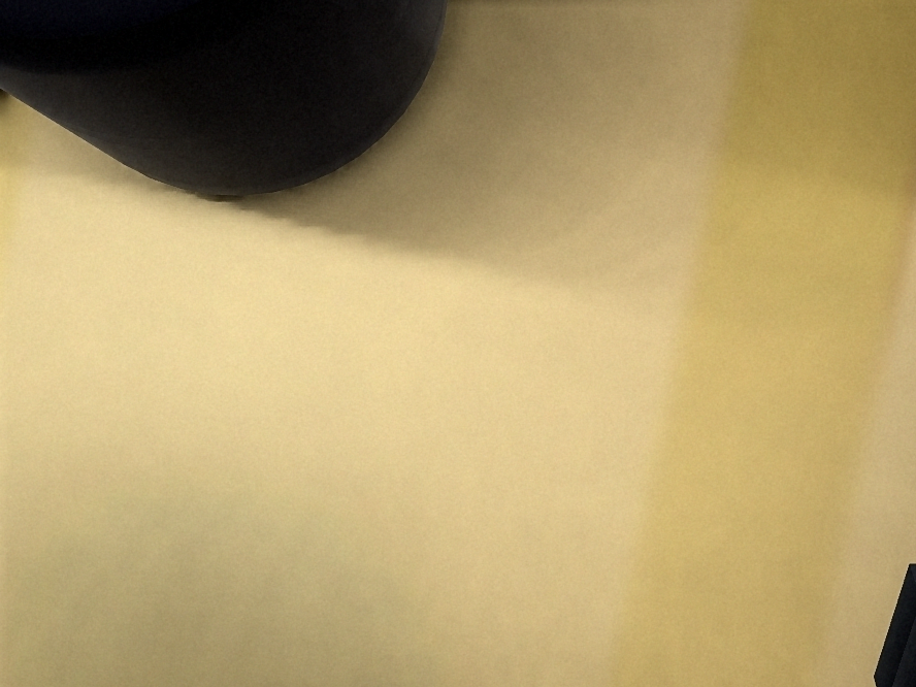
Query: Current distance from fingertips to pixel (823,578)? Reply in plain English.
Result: Approximately 162 mm.
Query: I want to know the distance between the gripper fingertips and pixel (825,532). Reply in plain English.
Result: The gap is 162 mm.
